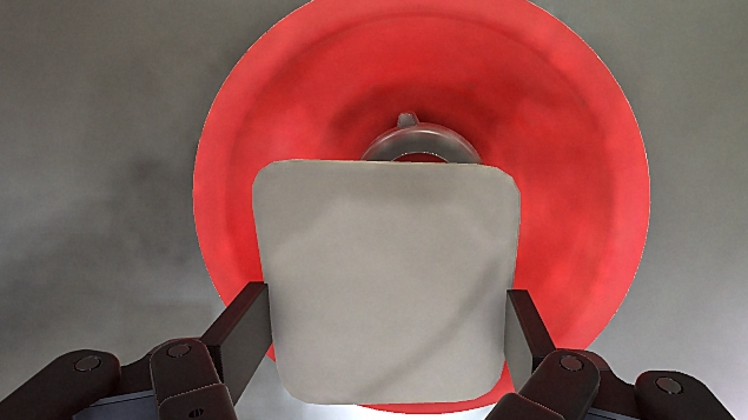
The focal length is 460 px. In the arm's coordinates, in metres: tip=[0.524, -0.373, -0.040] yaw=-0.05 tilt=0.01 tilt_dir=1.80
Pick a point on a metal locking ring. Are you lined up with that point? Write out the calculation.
Metal locking ring: at (411, 140)
Where the gripper would land: (399, 239)
Offset right in the image ≈ 0.006 m
Offset up in the image ≈ 0.047 m
Image right, in the arm's axes = (cos(yaw), sin(yaw)) = (cos(-0.05), sin(-0.05)) = (0.999, -0.050)
Image up, in the arm's axes = (-sin(yaw), cos(yaw)) = (0.050, 0.999)
Move = offset right · image right + offset up · image up = 0.006 · (0.999, -0.050) + 0.047 · (0.050, 0.999) = (0.008, 0.047) m
Target = tip + move = (0.524, -0.373) + (0.008, 0.047) = (0.532, -0.326) m
Distance to move = √(0.008² + 0.047²) = 0.048 m
Lined up (within 0.02 m)? 0.048 ≥ 0.02, so no
